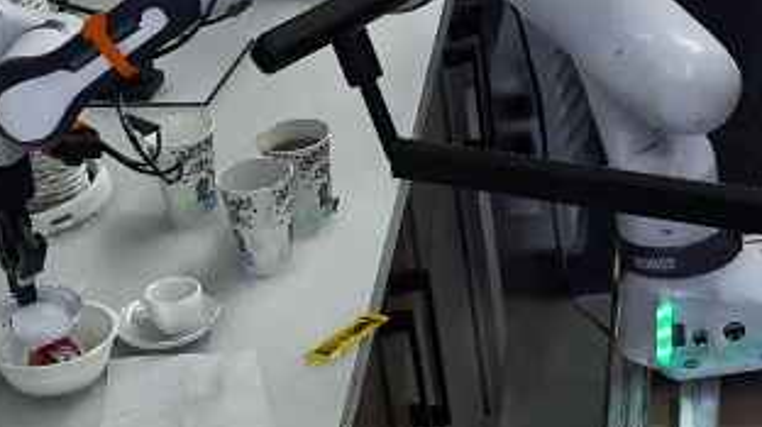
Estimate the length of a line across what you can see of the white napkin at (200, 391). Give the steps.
True size ≈ 17.4 cm
Edges: (103, 411), (261, 380)
Size in the image = sqrt((261 - 103)^2 + (411 - 380)^2) = 161 px
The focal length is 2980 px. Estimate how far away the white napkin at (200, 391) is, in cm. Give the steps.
Depth = focal length * true size / size in the image = 2980 * 17.4 / 161 = 322.1 cm
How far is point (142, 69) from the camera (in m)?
3.894
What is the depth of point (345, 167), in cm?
363.7
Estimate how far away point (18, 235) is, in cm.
319.8
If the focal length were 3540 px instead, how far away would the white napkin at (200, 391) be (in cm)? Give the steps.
Depth = focal length * true size / size in the image = 3540 * 17.4 / 161 = 382.6 cm
